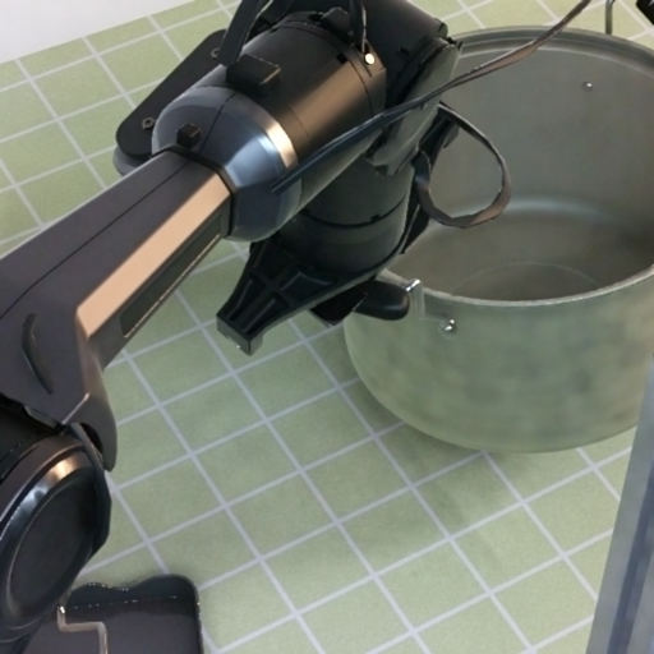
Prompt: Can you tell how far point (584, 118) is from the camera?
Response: about 1143 millimetres

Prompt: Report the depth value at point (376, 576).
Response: about 1063 millimetres

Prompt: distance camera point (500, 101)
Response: about 1146 millimetres

